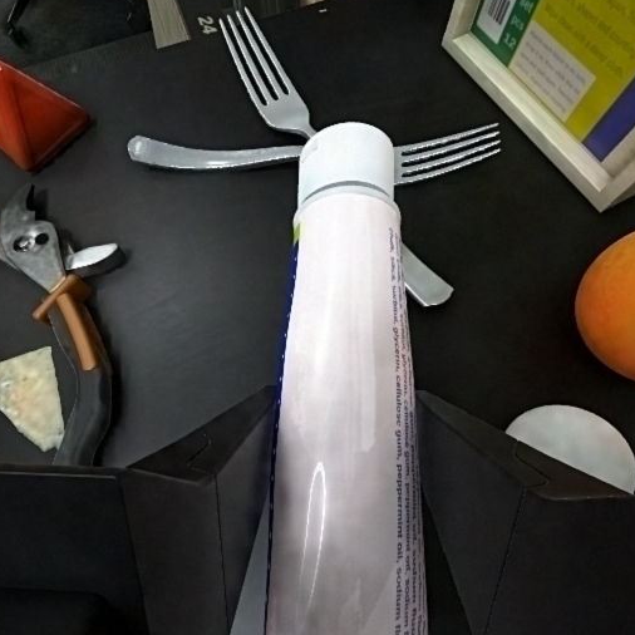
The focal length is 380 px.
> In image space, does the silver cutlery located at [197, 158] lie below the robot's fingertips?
No.
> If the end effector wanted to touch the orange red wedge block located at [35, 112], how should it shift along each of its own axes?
In the end effector's own frame, reaching the orange red wedge block located at [35, 112] takes a move of 0.153 m to the left, 0.099 m up and 0.119 m forward.
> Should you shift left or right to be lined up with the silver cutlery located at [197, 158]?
Horizontally, the silver cutlery located at [197, 158] is offset from the gripper to the left.
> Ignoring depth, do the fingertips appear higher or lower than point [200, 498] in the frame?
The fingertips are higher in the frame.
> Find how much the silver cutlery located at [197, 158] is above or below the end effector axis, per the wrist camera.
In the gripper frame, the vertical correction needed to align with the silver cutlery located at [197, 158] is 0.078 m up.
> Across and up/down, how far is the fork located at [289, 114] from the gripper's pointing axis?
To center the fork located at [289, 114] on the tool axis, the gripper moves 0.024 m to the left and 0.101 m up.
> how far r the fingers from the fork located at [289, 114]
The distance from the fingertips to the fork located at [289, 114] is 0.173 m.
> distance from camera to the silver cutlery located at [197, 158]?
From the look of it, the silver cutlery located at [197, 158] is 0.203 m from the camera.
